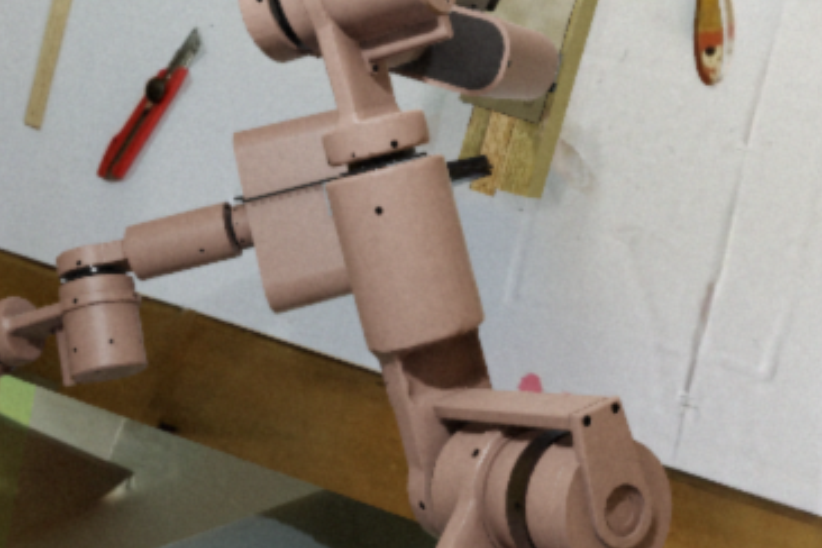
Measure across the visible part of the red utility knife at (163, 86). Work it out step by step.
True size ~ 17.4 cm
Edges: (105, 179), (199, 31)
Size in the image = sqrt((199 - 105)**2 + (179 - 31)**2) = 175 px
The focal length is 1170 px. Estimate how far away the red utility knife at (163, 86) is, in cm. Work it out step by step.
Distance from the camera = focal length * true size / size in the image = 1170 * 17.4 / 175 = 116.3 cm
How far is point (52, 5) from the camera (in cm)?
118.9
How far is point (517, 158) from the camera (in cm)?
94.3
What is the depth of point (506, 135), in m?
0.944
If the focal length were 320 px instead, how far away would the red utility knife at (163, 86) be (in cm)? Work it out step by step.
Distance from the camera = focal length * true size / size in the image = 320 * 17.4 / 175 = 31.8 cm
